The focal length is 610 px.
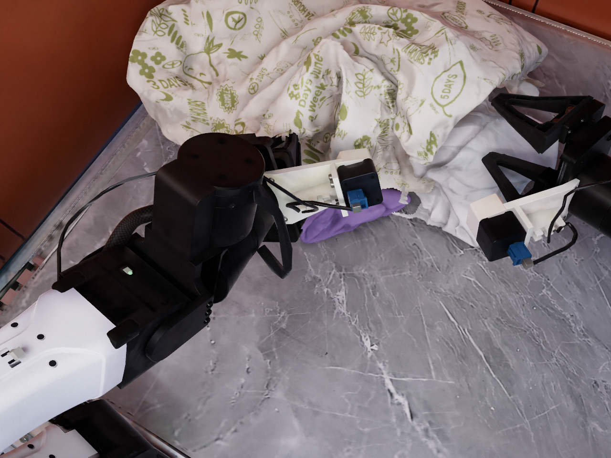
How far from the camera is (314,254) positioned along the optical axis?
2.359 ft

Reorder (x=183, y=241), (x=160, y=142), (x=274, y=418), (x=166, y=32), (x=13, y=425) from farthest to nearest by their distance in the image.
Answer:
(x=160, y=142) > (x=166, y=32) > (x=274, y=418) > (x=183, y=241) > (x=13, y=425)

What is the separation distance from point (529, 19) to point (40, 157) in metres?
0.681

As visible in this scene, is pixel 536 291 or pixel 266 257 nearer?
pixel 266 257

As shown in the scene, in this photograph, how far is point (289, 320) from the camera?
2.256ft

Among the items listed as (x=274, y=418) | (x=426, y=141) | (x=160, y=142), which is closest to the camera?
(x=426, y=141)

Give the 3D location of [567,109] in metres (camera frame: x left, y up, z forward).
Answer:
(-0.222, 0.102, 0.512)

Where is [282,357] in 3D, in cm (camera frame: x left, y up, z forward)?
(2.5, -14.2, 67.1)

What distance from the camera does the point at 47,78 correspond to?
707 millimetres

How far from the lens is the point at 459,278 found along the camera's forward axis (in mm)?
692

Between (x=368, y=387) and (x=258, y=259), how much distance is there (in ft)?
0.642

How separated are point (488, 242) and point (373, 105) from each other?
0.174 metres

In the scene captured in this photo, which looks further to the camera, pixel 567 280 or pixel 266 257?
pixel 567 280

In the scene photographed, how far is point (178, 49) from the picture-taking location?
73.5 centimetres

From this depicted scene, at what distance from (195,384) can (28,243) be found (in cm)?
32.1

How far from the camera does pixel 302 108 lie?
58.8cm

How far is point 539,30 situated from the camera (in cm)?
83.5

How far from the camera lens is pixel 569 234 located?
2.310 ft

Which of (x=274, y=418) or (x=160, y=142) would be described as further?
(x=160, y=142)

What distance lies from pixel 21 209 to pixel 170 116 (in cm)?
23.3

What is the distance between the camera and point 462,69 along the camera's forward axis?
571 millimetres

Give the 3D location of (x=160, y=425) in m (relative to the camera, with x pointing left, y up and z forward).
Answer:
(0.157, -0.212, 0.652)

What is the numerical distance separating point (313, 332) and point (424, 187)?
205mm
